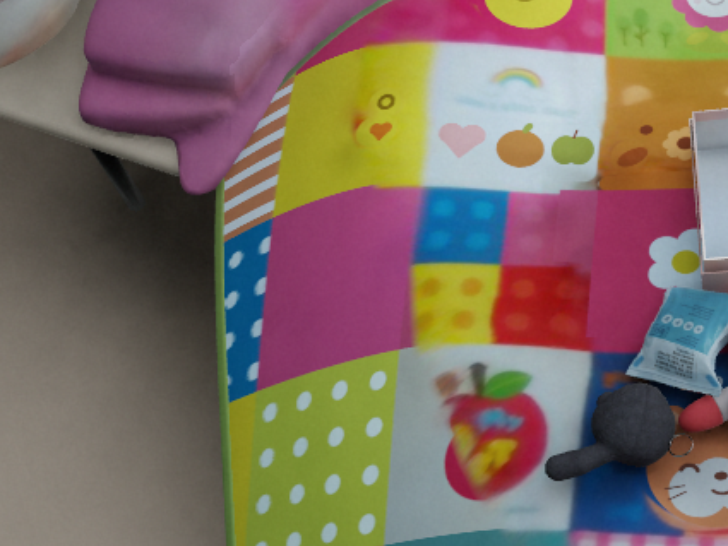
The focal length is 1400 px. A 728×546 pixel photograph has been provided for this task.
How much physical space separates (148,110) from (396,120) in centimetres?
39.1

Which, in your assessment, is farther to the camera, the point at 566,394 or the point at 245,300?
the point at 245,300

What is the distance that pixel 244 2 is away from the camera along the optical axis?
175.2 cm

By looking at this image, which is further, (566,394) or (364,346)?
(364,346)

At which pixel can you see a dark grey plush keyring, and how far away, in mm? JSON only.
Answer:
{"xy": [639, 430], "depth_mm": 1286}

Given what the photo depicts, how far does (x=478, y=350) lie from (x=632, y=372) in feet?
0.53

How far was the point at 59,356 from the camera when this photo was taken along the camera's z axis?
7.300 ft

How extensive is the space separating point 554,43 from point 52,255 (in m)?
1.05

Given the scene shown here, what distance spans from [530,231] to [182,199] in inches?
38.25

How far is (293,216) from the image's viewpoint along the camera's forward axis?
5.384ft

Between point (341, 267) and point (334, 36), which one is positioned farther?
point (334, 36)

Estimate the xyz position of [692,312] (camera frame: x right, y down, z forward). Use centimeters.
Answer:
(32.3, 3.9, 136.8)

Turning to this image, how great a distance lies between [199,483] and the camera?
2.04m

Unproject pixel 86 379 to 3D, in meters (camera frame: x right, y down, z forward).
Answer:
(-0.435, 0.166, 2.188)

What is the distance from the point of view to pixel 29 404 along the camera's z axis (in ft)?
7.17

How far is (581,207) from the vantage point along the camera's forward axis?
151.6 cm

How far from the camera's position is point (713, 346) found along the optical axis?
1344 mm

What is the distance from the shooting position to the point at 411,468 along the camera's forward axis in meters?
1.42
